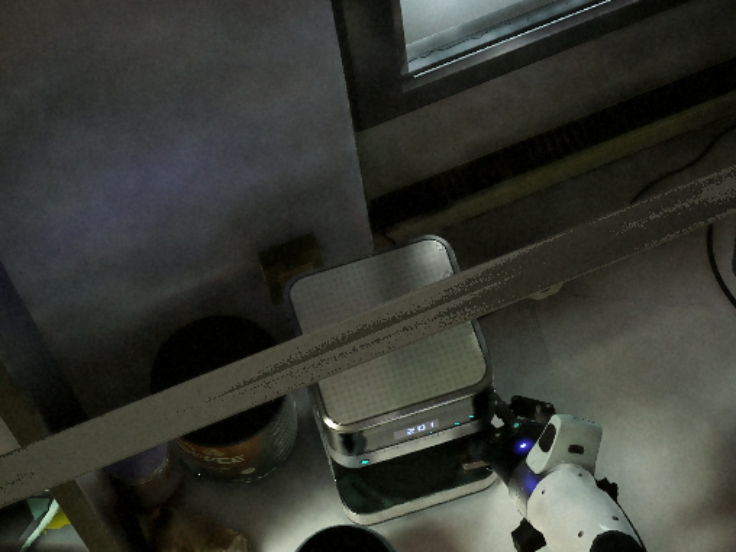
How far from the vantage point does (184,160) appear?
2.597 meters

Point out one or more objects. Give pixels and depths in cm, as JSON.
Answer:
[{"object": "small jar", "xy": [135, 499], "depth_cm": 291.1}]

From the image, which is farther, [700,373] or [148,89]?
[700,373]

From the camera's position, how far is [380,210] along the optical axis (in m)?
3.081

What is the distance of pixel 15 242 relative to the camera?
2.615 metres

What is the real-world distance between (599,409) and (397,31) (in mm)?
647

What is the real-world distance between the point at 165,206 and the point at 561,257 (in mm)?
1569

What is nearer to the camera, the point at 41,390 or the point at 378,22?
the point at 41,390

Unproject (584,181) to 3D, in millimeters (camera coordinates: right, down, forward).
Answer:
(297, -129, 3251)

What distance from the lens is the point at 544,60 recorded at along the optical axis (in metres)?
2.974

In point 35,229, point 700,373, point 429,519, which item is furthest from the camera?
point 700,373

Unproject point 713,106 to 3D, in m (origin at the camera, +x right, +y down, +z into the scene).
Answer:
(0.456, -0.224, 3.127)

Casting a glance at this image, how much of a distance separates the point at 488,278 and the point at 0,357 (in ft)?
3.347

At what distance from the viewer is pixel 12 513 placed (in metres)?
2.667

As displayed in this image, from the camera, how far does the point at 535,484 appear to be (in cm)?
266.4

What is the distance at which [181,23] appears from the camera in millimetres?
2338

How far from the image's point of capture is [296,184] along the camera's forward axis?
9.056 feet

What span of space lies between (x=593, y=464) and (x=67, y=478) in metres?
1.631
